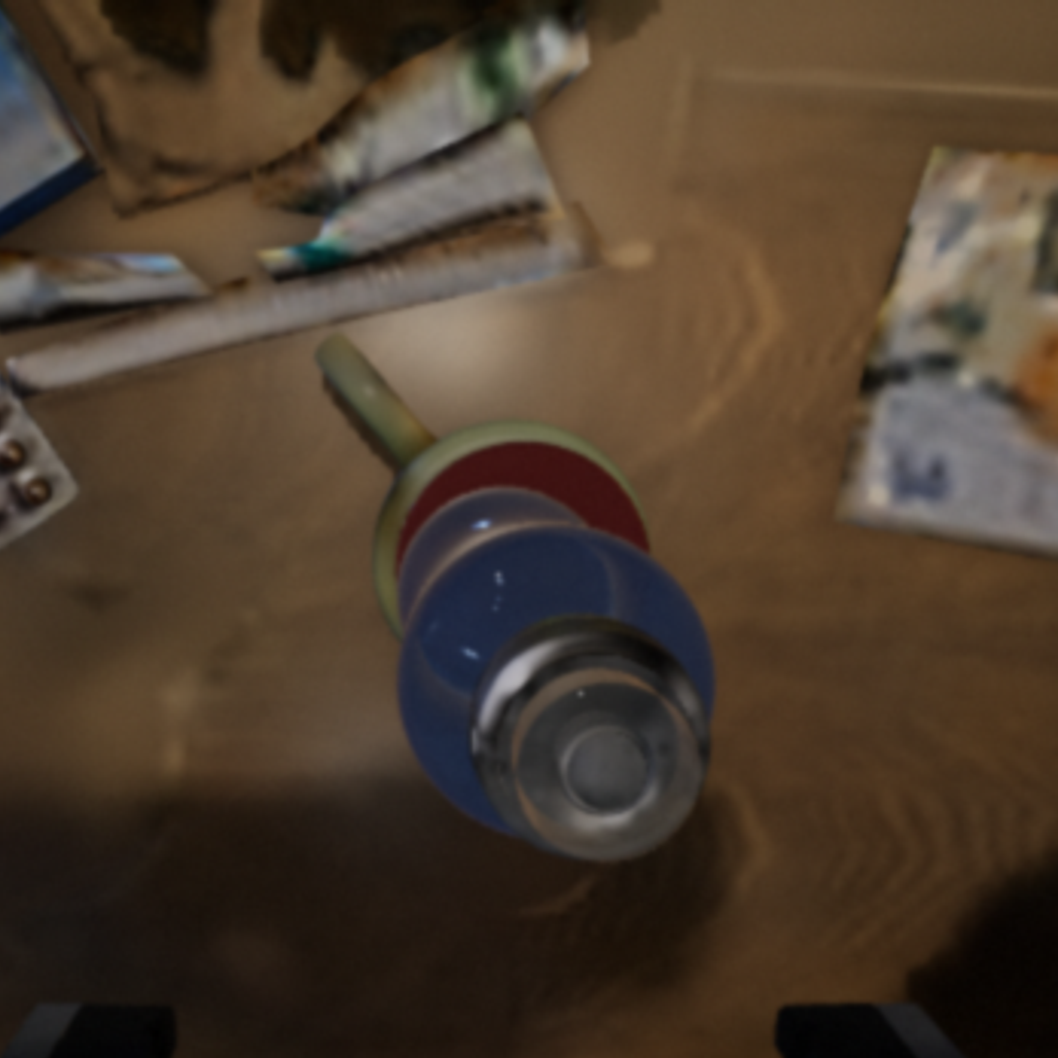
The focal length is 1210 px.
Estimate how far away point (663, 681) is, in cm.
19.8
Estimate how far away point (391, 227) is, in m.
0.477
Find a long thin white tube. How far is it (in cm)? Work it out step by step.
Location: (498, 263)
Opposite edges: (9, 366), (597, 231)
Size in pixels = √((597 - 9)² + (366 - 231)²) = 603 px
Physical size ≈ 24.3 cm
Distance = focal length × physical size / size in pixels = 1210 × 24.3 / 603 = 48.8 cm
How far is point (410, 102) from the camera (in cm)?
47.1
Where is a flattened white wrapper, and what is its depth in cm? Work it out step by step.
Location: (400, 114)
Opposite edges: (283, 211), (585, 13)
Size in pixels = √((585 - 283)² + (211 - 13)²) = 361 px
Physical size ≈ 14.1 cm
Distance = focal length × physical size / size in pixels = 1210 × 14.1 / 361 = 47.3 cm
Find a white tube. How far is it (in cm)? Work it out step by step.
Location: (464, 187)
Opposite edges: (269, 274), (545, 163)
Size in pixels = √((545 - 269)² + (274 - 163)²) = 297 px
Physical size ≈ 11.7 cm
Distance = focal length × physical size / size in pixels = 1210 × 11.7 / 297 = 47.7 cm
